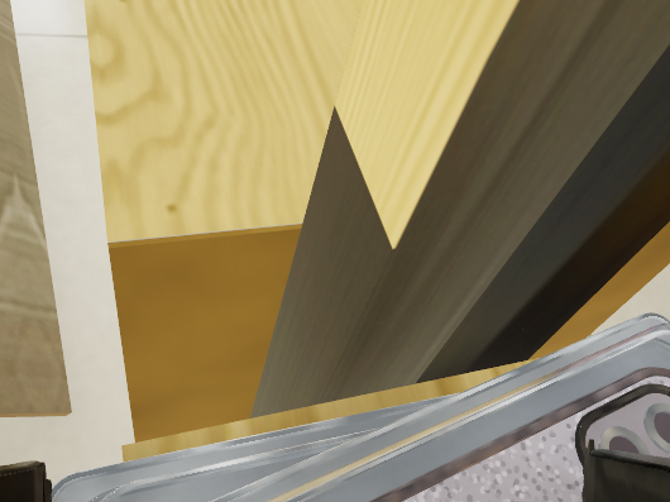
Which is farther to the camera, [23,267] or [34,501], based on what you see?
[23,267]

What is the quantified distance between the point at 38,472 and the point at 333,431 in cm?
7.1

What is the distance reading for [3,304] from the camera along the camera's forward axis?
1.066ft

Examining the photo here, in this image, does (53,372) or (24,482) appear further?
(53,372)

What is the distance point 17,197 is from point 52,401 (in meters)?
0.134

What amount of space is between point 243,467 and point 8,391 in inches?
8.18

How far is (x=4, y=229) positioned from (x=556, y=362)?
316 millimetres

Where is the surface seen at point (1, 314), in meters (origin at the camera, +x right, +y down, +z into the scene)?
(-0.170, 0.032, 0.321)

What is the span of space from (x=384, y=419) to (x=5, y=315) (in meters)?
0.245

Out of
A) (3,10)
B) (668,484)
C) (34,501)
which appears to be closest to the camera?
(668,484)

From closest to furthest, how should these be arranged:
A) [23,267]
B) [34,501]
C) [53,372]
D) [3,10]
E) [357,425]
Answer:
[34,501], [357,425], [53,372], [23,267], [3,10]

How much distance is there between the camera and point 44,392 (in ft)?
1.043

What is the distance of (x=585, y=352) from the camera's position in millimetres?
166

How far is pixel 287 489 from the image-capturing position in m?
0.129

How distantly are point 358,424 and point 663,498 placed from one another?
8.7 cm

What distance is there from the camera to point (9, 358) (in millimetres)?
310

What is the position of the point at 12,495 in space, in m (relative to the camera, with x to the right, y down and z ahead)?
(-0.048, 0.036, 0.092)

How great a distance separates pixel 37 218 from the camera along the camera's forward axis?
387 millimetres

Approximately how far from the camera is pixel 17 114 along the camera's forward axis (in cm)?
42.8

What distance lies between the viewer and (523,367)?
0.157m

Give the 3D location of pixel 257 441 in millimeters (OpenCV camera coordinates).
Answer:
(-18, 45, 146)

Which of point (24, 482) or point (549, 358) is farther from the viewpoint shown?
point (549, 358)

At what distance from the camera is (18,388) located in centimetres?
30.5
